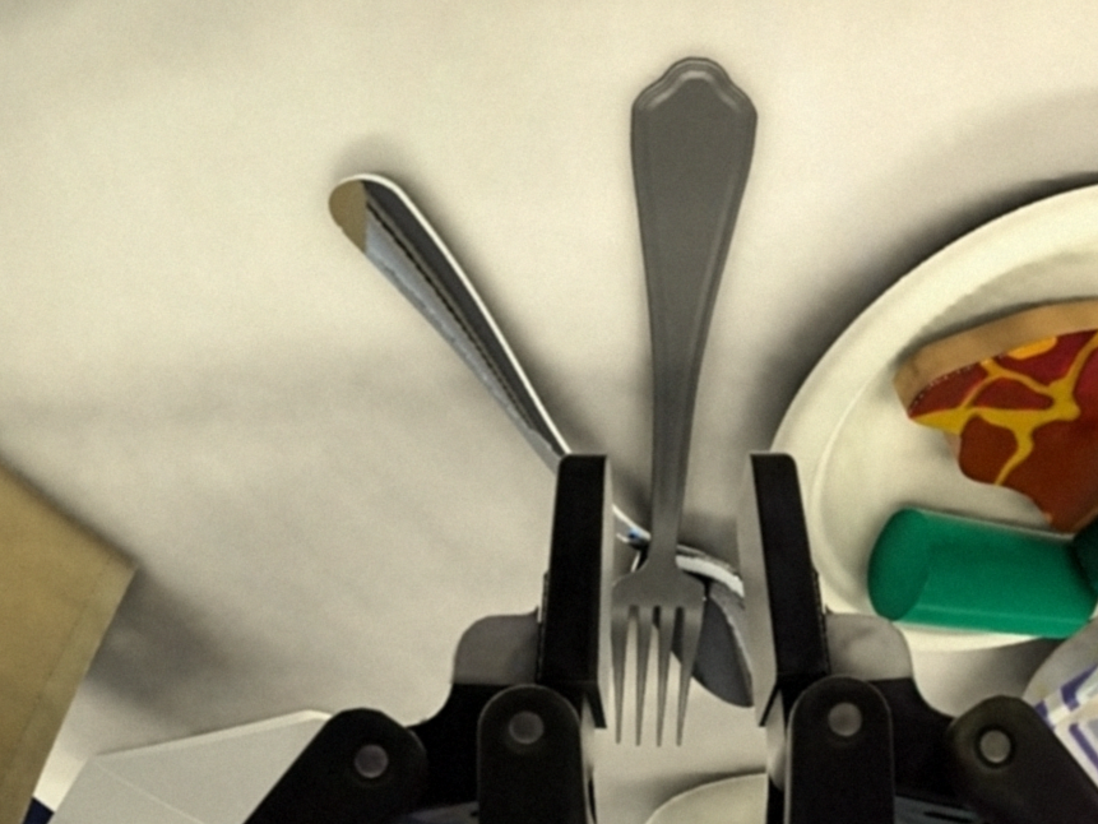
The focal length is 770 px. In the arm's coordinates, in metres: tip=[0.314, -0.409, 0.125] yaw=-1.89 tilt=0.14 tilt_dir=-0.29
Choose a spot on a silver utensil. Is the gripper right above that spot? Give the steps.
Silver utensil: pixel (688, 149)
Where the gripper would land: (670, 339)
Error right in the picture ≈ 0.002 m
Error up in the picture ≈ 0.040 m
Picture right, in the arm's axes = (cos(yaw), sin(yaw)) = (cos(-1.89), sin(-1.89)) = (-0.314, -0.949)
Picture up, in the arm's axes = (-sin(yaw), cos(yaw)) = (0.949, -0.314)
Move = error right × picture right + error up × picture up = 0.002 × (-0.314, -0.949) + 0.040 × (0.949, -0.314) = (0.037, -0.014) m
Target = tip + move = (0.314, -0.409) + (0.037, -0.014) = (0.351, -0.423) m
Length of the move = √(0.037² + (-0.014)²) = 0.040 m
Lined up (within 0.02 m)? 0.040 ≥ 0.02, so no
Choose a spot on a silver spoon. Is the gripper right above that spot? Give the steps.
Silver spoon: pixel (393, 253)
Where the gripper would land: (670, 339)
Error right in the picture ≈ -0.054 m
Error up in the picture ≈ 0.020 m
Picture right, in the arm's axes = (cos(yaw), sin(yaw)) = (cos(-1.89), sin(-1.89)) = (-0.314, -0.949)
Picture up, in the arm's axes = (-sin(yaw), cos(yaw)) = (0.949, -0.314)
Move = error right × picture right + error up × picture up = -0.054 × (-0.314, -0.949) + 0.020 × (0.949, -0.314) = (0.036, 0.045) m
Target = tip + move = (0.314, -0.409) + (0.036, 0.045) = (0.350, -0.364) m
Length of the move = √(0.036² + 0.045²) = 0.058 m
Lined up (within 0.02 m)? 0.058 ≥ 0.02, so no
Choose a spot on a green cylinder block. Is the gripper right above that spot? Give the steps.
Green cylinder block: pixel (1031, 565)
Where the gripper would land: (670, 339)
Error right in the picture ≈ 0.092 m
Error up in the picture ≈ -0.057 m
Picture right, in the arm's axes = (cos(yaw), sin(yaw)) = (cos(-1.89), sin(-1.89)) = (-0.314, -0.949)
Picture up, in the arm's axes = (-sin(yaw), cos(yaw)) = (0.949, -0.314)
Move = error right × picture right + error up × picture up = 0.092 × (-0.314, -0.949) + (-0.057) × (0.949, -0.314) = (-0.083, -0.069) m
Target = tip + move = (0.314, -0.409) + (-0.083, -0.069) = (0.231, -0.478) m
Length of the move = √((-0.083)² + (-0.069)²) = 0.108 m
Lined up (within 0.02 m)? 0.108 ≥ 0.02, so no
